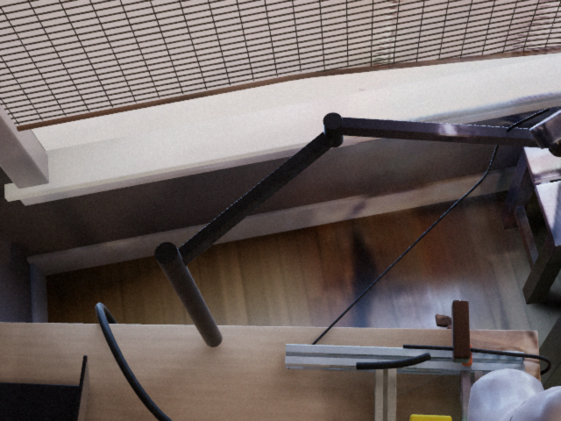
[request] I want to know how far the surface at (x=275, y=232) is from the camera. Use m. No need to be exact.
[reply] 2.6
[request] At what distance from the camera does the surface at (x=266, y=248) appear? Use m. No need to be exact.
[reply] 2.5
[request] How far off is the surface at (x=401, y=269) from whoever took this picture? Use m. No need to be exact.
[reply] 2.5
[request] Tell me the distance between the camera and the surface at (x=430, y=327). Use m. No need to be exact.
[reply] 2.4
[request] farther from camera: the surface at (x=171, y=404) than the surface at (x=27, y=145)? Return a boolean.
[reply] False
[request] Tell me the distance from the viewpoint to the surface at (x=136, y=410). Use m. No need to be exact.
[reply] 1.6
[request] I'm wondering how far the surface at (x=266, y=248) is from the surface at (x=27, y=145). Use m. No need to be exact.
[reply] 0.8
